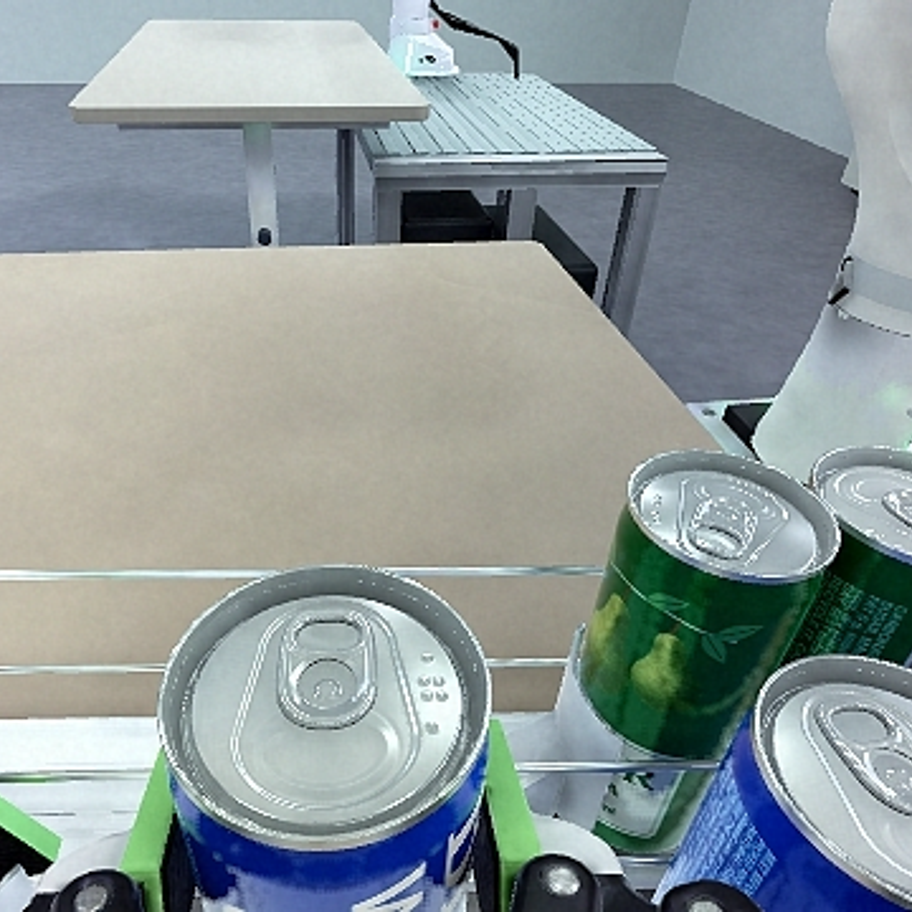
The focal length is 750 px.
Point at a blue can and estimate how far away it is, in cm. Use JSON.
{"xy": [290, 756], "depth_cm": 11.0}
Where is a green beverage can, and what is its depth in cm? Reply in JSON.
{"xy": [738, 543], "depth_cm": 19.0}
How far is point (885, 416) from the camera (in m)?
0.571
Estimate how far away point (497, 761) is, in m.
0.136
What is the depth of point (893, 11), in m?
0.489
